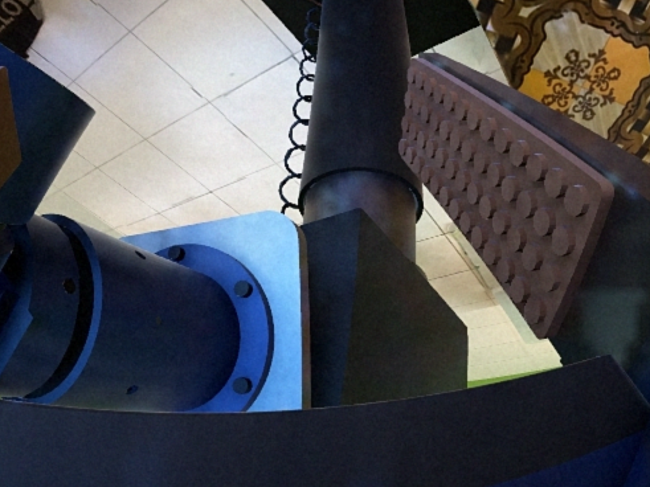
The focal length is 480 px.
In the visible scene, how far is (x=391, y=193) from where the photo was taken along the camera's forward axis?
542mm

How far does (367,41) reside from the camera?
66.2 cm

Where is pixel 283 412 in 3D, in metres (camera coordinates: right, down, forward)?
(-0.001, 0.007, 0.020)

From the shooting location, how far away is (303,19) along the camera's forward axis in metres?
1.014

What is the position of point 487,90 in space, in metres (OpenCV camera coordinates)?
(0.025, -0.021, 0.066)

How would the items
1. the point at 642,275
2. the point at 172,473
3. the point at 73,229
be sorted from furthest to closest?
the point at 73,229 > the point at 642,275 > the point at 172,473

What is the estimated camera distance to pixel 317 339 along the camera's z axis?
35.7cm

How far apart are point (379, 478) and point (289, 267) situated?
27.7 centimetres

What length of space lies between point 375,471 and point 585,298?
0.041 m

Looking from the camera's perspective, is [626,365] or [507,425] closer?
[507,425]

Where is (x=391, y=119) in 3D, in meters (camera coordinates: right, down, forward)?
(0.086, -0.149, 0.587)

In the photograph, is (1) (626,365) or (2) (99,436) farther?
(1) (626,365)

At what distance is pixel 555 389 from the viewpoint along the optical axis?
0.022 m

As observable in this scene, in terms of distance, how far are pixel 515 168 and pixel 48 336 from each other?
162mm

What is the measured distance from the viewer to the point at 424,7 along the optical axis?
0.967 meters

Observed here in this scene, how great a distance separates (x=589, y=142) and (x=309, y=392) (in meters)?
0.253

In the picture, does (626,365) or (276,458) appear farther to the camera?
(626,365)

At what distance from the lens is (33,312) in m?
0.146

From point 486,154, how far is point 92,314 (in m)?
0.168

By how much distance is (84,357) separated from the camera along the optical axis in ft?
0.558

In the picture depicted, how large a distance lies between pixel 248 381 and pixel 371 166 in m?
0.332

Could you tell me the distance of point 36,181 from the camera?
0.125 metres

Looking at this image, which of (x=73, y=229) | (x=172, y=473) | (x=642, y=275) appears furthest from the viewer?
(x=73, y=229)
